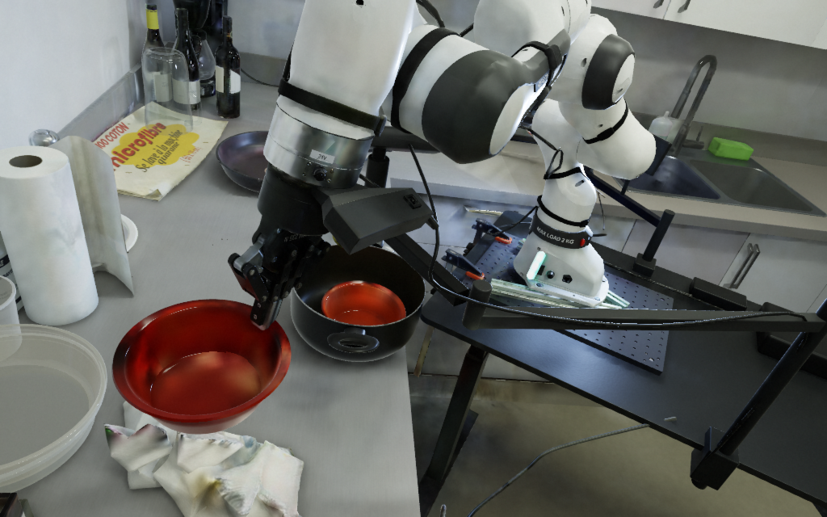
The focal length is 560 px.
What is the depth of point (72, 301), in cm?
93.2
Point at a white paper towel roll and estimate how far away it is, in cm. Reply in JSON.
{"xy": [60, 210], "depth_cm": 84.7}
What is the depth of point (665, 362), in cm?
117.9
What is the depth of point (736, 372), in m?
1.191
